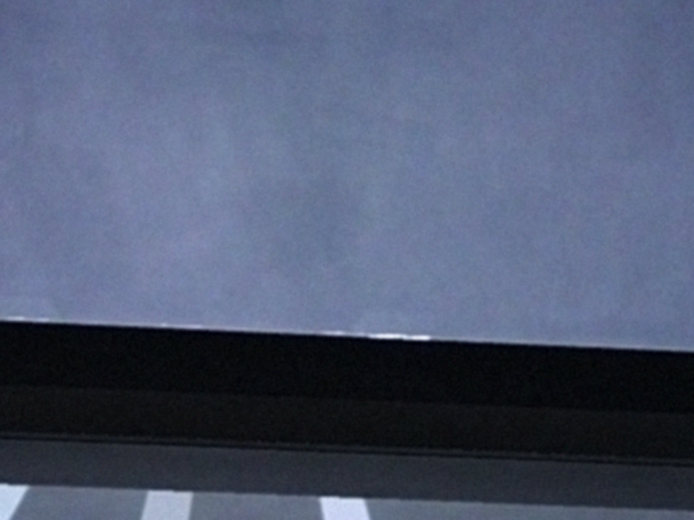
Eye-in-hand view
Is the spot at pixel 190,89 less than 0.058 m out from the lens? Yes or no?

No.

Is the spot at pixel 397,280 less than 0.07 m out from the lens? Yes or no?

No.

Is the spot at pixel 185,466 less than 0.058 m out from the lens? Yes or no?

No.

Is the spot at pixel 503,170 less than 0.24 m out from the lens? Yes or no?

Yes.

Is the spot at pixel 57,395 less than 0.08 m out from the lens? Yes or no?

No.

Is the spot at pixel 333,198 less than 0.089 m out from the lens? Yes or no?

No.

